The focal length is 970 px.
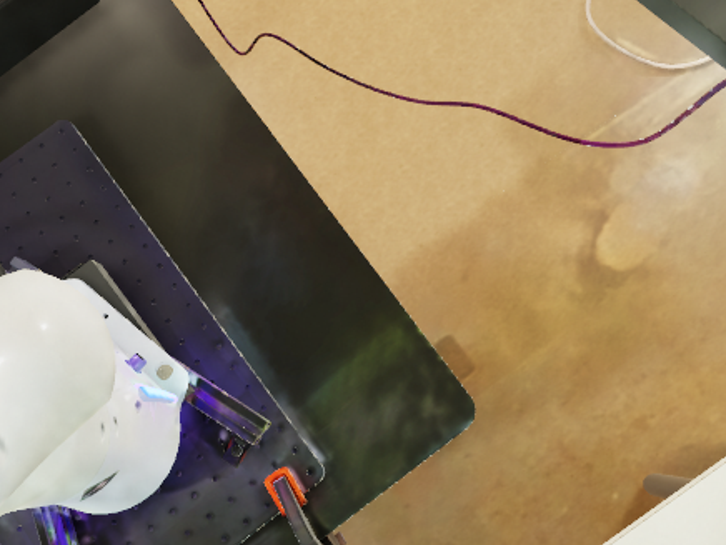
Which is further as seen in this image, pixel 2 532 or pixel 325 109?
pixel 325 109

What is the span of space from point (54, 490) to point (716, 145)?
148.6 centimetres

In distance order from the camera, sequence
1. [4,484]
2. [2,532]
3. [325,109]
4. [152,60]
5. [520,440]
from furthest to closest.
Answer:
[325,109], [520,440], [152,60], [2,532], [4,484]

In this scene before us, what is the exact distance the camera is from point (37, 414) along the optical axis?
1.768 feet

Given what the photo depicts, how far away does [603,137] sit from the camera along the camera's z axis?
1846mm

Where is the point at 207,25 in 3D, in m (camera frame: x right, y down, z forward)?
(-0.306, -0.486, 1.945)

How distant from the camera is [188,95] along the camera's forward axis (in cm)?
102.9

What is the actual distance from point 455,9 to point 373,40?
173 millimetres

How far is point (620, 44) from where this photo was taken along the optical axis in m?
1.88

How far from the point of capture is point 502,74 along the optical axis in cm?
188.3

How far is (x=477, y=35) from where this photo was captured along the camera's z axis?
6.233ft

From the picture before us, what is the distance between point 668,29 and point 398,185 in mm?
611

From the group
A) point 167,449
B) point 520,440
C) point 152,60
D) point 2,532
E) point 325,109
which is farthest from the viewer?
point 325,109

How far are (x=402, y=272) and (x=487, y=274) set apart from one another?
0.523ft

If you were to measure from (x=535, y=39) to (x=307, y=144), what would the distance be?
49.0cm

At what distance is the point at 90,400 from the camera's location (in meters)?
0.57

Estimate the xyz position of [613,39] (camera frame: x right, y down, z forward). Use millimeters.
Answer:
(488, -454, 1878)

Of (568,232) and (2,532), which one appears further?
(568,232)

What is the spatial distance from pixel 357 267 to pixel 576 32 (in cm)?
110.1

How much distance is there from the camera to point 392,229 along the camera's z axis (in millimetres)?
1846

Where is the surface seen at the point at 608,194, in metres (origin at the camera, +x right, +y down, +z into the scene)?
(0.465, -0.148, 1.826)

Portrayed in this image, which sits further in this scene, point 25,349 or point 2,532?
point 2,532

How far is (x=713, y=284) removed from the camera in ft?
5.84
